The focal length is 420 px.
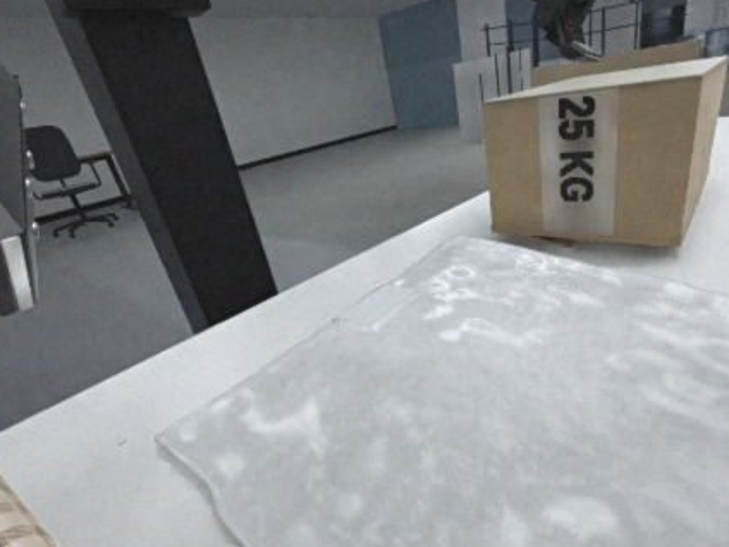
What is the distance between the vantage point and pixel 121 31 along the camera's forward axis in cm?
66.9

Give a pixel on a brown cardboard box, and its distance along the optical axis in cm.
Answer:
(595, 164), 27.2 cm

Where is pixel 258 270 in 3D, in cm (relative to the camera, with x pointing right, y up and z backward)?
(-20.1, 0.4, -86.7)

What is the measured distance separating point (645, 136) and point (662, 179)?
30 millimetres

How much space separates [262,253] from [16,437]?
636mm

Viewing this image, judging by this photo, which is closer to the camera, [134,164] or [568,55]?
[568,55]

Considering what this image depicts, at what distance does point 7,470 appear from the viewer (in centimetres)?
21.8

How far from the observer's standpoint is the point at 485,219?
16.20 inches

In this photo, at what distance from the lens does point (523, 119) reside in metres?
0.294

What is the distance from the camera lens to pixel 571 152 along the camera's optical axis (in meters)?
0.280

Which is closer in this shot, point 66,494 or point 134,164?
point 66,494

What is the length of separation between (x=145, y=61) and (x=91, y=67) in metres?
0.079

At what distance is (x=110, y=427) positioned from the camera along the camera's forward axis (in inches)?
9.09

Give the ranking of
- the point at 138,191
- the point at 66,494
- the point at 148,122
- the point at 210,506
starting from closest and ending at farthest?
the point at 210,506, the point at 66,494, the point at 148,122, the point at 138,191

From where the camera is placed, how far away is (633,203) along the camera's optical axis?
26.5 cm

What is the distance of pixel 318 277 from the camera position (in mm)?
359

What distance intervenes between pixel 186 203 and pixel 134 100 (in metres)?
0.165

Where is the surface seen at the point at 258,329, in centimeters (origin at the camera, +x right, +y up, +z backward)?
(-6.9, -3.8, -29.6)
